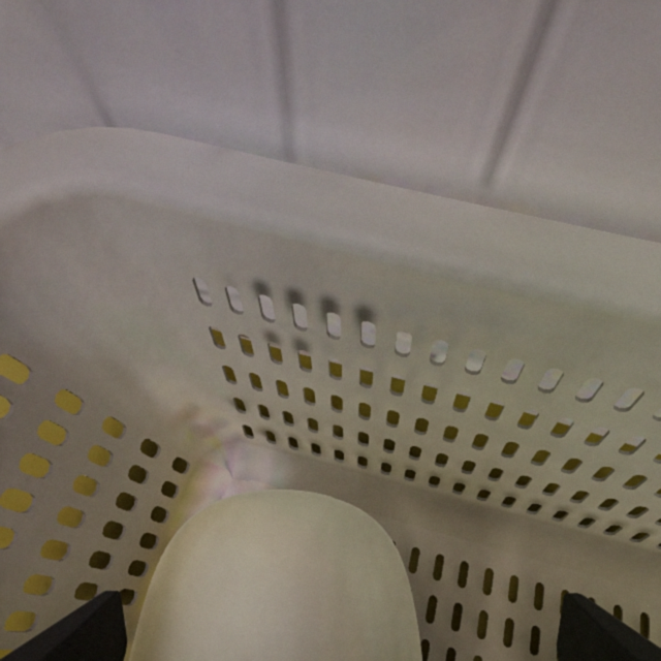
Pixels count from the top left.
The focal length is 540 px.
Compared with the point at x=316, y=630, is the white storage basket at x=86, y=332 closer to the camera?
no
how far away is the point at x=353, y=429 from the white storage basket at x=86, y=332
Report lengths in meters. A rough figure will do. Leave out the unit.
0.07
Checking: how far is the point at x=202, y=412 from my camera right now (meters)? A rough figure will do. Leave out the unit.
0.16
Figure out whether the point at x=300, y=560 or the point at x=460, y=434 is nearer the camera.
point at x=300, y=560
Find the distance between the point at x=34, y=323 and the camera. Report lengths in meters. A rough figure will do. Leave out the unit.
0.11
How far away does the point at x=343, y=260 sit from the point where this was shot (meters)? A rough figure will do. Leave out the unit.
0.10
